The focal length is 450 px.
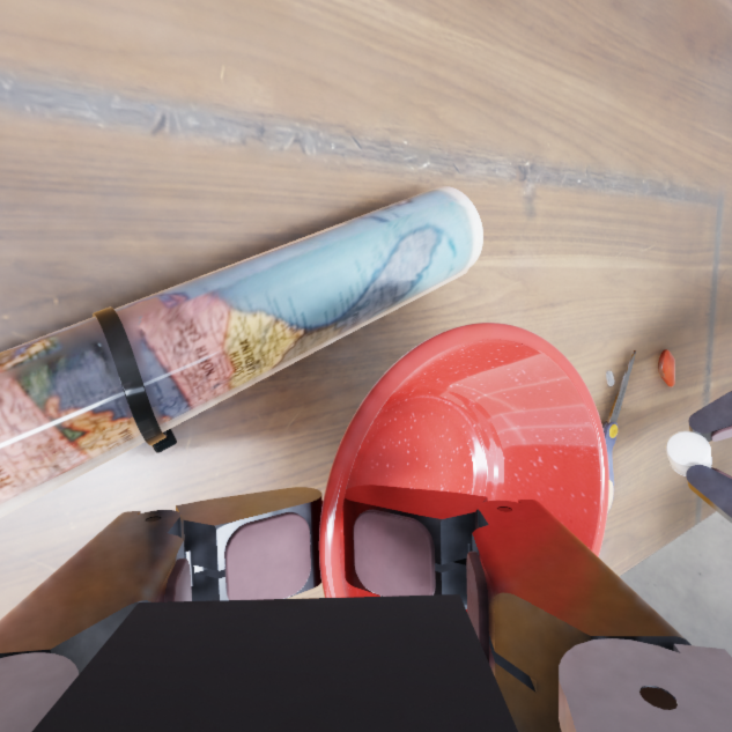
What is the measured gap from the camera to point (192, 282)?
0.222 m

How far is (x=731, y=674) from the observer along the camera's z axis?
77mm

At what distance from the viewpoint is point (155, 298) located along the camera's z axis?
21.1cm

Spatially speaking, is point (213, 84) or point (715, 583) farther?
point (715, 583)

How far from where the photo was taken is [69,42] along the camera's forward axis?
0.713 feet

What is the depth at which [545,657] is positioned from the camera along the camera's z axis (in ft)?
0.314

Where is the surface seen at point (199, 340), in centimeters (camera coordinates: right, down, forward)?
(-7.7, -1.2, 20.6)

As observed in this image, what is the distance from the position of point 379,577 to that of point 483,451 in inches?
4.79

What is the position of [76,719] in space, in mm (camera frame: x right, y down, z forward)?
(-25, 30, 38)

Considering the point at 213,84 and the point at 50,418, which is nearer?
the point at 50,418

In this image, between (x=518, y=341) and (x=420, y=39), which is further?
(x=420, y=39)

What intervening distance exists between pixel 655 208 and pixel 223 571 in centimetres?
61.6

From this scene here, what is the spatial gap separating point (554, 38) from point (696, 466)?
40.4 centimetres

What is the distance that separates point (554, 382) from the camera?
0.736 feet

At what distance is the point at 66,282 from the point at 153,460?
0.106m

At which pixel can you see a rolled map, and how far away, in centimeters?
(160, 368), 19.8 centimeters

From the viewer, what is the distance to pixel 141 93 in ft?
0.777

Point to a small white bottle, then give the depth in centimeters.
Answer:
(681, 450), 42.5 centimeters

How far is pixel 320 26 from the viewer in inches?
11.45
